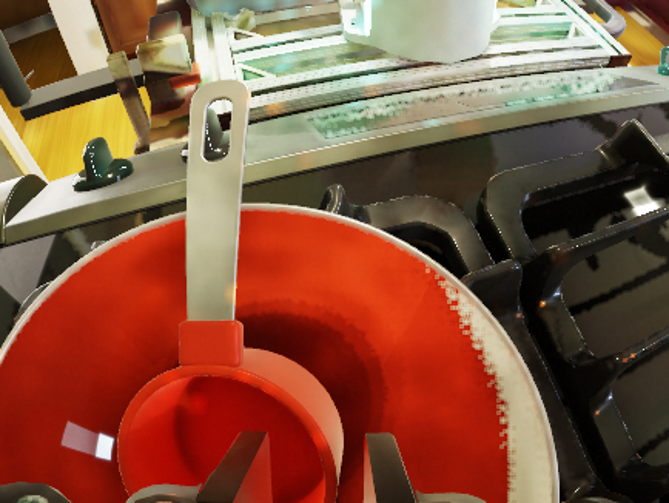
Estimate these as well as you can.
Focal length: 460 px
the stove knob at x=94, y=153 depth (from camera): 10.5 inches
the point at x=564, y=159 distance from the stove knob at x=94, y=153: 11.3 inches
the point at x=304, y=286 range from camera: 4.9 inches
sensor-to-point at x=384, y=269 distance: 4.4 inches
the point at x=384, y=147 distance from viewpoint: 10.6 inches
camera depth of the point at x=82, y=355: 4.3 inches
